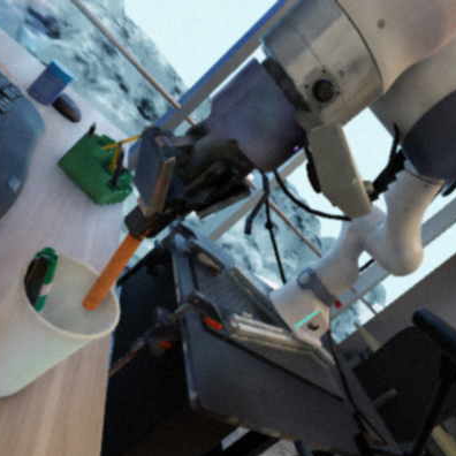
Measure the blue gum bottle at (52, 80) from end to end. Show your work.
Actual size ≈ 10.2 cm
Edges: (35, 99), (65, 67)
Size in pixels = sqrt((65 - 35)^2 + (99 - 67)^2) = 44 px
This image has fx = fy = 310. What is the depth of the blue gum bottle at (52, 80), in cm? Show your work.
Distance = focal length * actual size / size in pixels = 310 * 10.2 / 44 = 71.9 cm
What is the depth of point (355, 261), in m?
0.833
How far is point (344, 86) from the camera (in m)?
0.202
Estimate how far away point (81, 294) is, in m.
0.314
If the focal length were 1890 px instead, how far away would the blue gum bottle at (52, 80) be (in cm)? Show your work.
Distance = focal length * actual size / size in pixels = 1890 * 10.2 / 44 = 438.1 cm
